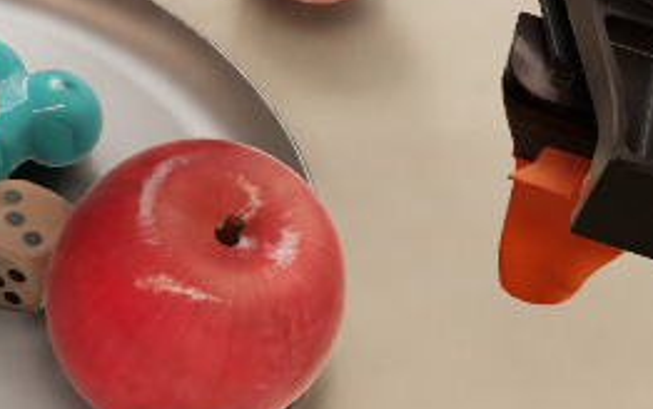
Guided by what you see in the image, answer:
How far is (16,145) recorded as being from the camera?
0.33 meters

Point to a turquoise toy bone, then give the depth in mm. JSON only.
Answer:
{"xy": [61, 115], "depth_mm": 334}

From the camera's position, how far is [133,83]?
1.290 ft

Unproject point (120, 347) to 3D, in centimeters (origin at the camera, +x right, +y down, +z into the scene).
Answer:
(-5.0, 3.5, 25.6)

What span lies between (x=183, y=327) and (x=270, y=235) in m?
0.04

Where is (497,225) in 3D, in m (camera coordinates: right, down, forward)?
(0.064, 0.008, 0.412)

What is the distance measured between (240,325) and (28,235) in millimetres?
80

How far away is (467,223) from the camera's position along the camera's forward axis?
0.41 metres

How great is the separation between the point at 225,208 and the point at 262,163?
17 millimetres

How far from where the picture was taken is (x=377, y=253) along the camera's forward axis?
0.38m

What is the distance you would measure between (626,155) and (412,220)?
0.23 metres

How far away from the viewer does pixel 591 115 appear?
0.679ft

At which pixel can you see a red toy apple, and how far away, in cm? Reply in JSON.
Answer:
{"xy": [150, 303], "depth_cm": 25.2}

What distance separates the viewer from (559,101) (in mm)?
208

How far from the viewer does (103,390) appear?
268 mm

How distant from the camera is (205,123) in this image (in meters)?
0.39
